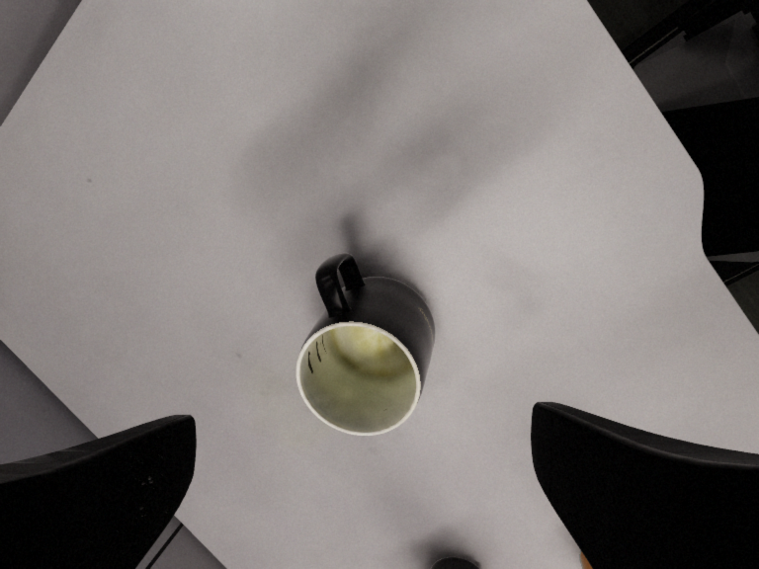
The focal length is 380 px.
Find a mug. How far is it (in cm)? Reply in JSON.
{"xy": [340, 381], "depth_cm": 30.8}
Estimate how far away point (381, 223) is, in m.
0.31
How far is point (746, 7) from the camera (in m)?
0.24
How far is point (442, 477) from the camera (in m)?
0.36
